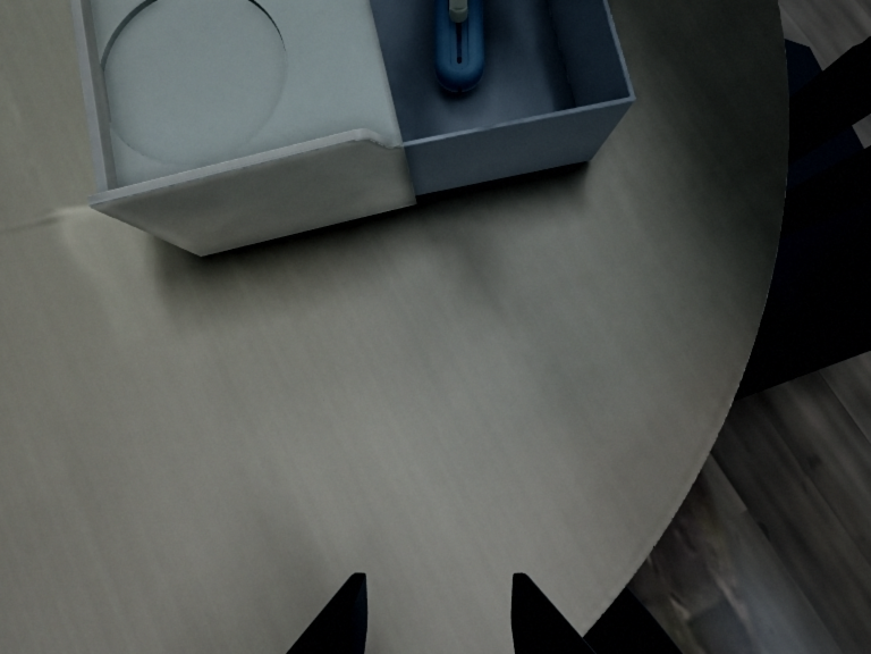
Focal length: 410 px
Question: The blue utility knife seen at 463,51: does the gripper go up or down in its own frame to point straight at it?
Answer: up

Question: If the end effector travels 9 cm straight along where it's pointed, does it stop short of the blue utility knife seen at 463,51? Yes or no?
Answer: yes

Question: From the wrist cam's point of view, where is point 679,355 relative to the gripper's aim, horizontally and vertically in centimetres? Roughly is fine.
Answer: 15 cm right / 1 cm up

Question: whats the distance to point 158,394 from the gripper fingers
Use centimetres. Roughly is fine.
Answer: approximately 24 cm

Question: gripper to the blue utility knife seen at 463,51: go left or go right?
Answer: right

